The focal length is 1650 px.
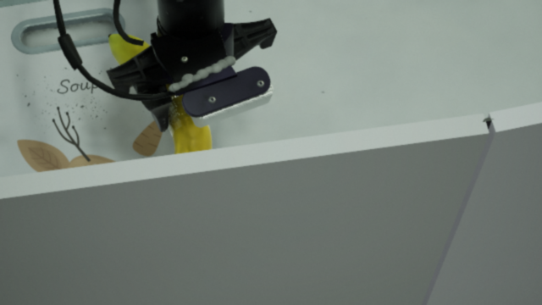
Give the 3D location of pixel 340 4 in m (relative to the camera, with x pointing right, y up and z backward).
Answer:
(0.071, 0.150, -1.682)

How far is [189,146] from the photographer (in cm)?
149.5

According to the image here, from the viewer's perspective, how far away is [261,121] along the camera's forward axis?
1612mm

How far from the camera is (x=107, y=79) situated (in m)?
1.609

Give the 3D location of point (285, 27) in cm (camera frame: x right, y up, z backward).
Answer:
(1.5, 12.6, -166.5)

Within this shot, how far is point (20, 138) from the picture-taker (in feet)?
5.152

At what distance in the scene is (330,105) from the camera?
1.626 metres

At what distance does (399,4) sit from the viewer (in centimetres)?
168.8

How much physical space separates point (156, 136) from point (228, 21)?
157 mm

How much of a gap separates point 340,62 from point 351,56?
0.53 inches

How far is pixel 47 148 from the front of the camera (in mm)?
1567

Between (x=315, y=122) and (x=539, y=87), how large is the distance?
0.231 metres

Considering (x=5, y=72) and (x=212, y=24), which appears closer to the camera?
(x=212, y=24)

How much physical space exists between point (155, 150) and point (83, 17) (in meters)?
0.165

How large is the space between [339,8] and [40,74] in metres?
0.311

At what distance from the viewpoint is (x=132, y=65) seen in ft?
4.796

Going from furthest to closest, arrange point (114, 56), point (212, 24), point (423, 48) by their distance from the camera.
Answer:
1. point (423, 48)
2. point (114, 56)
3. point (212, 24)

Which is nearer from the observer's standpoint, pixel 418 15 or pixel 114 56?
pixel 114 56

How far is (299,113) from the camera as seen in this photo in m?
1.619

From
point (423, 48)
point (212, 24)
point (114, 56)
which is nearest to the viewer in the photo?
point (212, 24)

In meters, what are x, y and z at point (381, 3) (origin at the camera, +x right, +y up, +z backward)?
(0.113, 0.152, -1.687)

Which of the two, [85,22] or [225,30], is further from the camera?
[85,22]

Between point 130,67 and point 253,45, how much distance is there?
11.1cm
